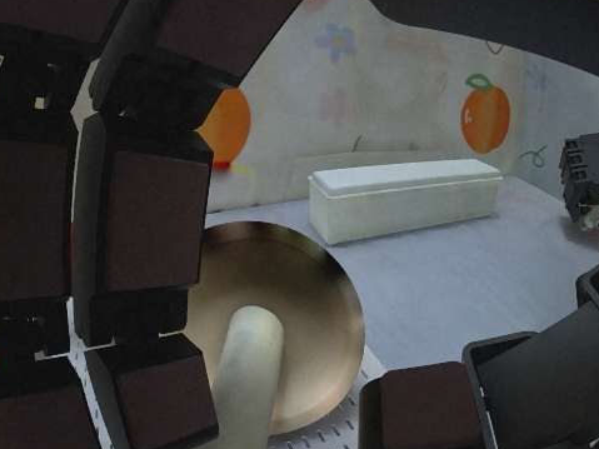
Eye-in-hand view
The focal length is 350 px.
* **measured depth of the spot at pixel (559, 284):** 38.8 centimetres
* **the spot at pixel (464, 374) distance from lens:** 6.7 centimetres
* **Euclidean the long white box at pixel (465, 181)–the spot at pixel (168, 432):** 55.3 centimetres
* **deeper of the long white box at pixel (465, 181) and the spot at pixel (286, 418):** The long white box at pixel (465, 181)
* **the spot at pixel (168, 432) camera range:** 6.5 centimetres
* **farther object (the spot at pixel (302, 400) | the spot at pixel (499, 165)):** The spot at pixel (499, 165)
